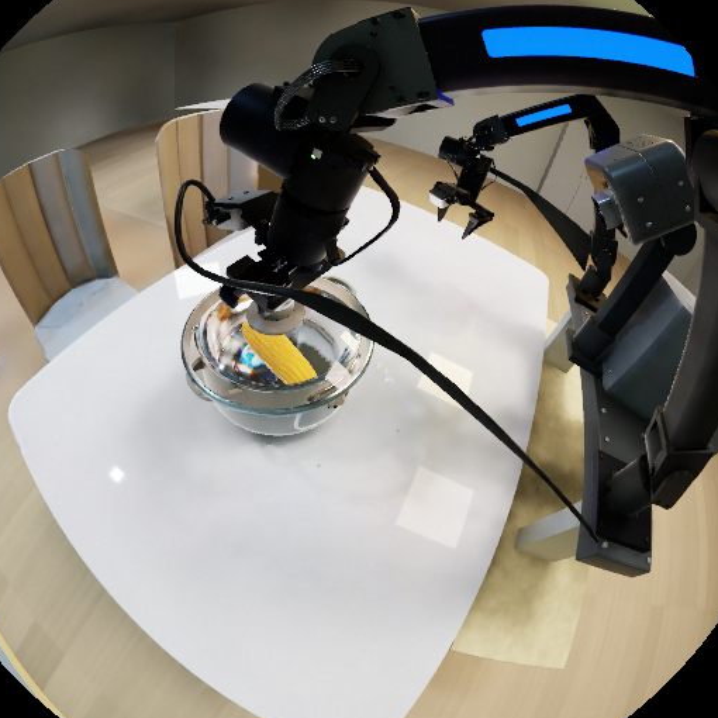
What is the depth separation between the chair at pixel (44, 249) and the point at (202, 225), the farther of the two?
Options: 44.6 cm | 92.8 cm
Answer: 44.6 cm
What is the depth separation between the point at (352, 109) and the point at (524, 459), the farther of the two?
Options: 1.5 cm | 8.4 cm | 2.6 cm | 4.7 cm
Answer: 8.4 cm
What is the depth separation between the point at (317, 530) and the point at (451, 273), the farther of the two?
Options: 47.7 cm | 24.4 cm
Answer: 47.7 cm
What is the depth separation between the point at (268, 532) and the point at (128, 361), the farther of the two?
Options: 11.4 cm | 7.1 cm
Answer: 11.4 cm
If you stretched a string from the chair at pixel (44, 249) straight to the point at (268, 532), how long would it be?
Options: 126.2 cm | 79.7 cm
Answer: 126.2 cm
